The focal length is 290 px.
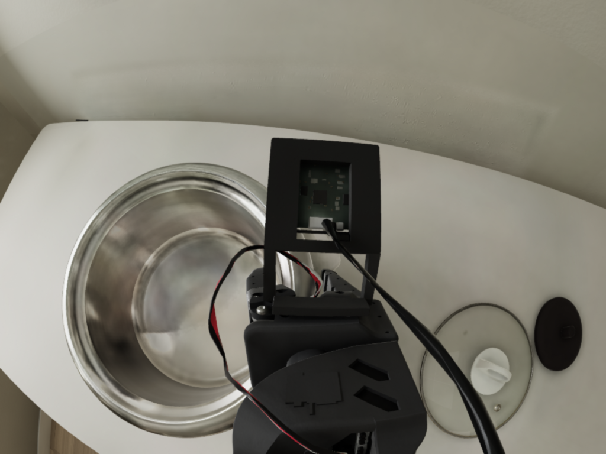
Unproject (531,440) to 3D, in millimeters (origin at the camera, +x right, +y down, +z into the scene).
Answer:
(344, 321, 246)

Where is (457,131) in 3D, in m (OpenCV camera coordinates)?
(0.275, -0.170, 0.439)

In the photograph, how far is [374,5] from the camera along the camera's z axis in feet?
0.922

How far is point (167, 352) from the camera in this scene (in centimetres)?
25.9

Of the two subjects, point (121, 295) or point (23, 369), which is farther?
point (23, 369)

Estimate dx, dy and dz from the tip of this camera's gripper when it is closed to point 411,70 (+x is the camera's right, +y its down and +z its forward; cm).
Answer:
(16.0, -26.5, 14.9)

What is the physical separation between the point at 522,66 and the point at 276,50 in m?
0.370

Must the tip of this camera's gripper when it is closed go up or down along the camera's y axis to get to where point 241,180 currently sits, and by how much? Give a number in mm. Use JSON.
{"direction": "up", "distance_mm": 71}

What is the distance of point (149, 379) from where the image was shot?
0.212 m

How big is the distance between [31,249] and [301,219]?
24.68 inches

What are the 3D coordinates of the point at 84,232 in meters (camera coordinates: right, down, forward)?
(-0.199, 0.005, 0.209)

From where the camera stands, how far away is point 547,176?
0.450 metres

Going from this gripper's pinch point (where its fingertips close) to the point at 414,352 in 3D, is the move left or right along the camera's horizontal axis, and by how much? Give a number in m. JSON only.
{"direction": "right", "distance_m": 0.143}

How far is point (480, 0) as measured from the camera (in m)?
0.224

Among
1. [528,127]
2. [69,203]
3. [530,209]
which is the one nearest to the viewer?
[528,127]

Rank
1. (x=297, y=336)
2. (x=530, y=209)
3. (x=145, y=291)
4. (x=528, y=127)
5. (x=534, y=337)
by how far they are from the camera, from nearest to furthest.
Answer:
(x=297, y=336)
(x=145, y=291)
(x=534, y=337)
(x=528, y=127)
(x=530, y=209)

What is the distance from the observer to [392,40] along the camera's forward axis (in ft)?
1.059

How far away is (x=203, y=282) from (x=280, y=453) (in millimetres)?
238

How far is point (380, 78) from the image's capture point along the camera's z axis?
389 millimetres

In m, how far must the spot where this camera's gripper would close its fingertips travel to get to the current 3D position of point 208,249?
0.141

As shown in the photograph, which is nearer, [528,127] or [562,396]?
[562,396]

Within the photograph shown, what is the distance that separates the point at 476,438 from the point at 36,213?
35.29 inches

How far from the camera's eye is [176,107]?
53.5 centimetres

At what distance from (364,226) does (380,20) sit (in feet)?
1.105

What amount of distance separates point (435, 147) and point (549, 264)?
0.996 ft

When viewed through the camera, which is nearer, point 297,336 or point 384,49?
point 297,336

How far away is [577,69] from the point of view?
23.4 cm
